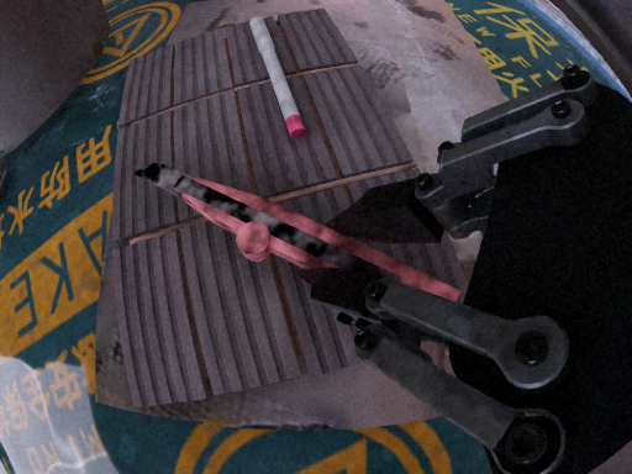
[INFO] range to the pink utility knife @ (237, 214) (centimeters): 14.0
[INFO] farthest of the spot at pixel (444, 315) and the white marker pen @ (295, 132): white marker pen @ (295, 132)
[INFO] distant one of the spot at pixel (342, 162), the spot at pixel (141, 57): spot at pixel (141, 57)
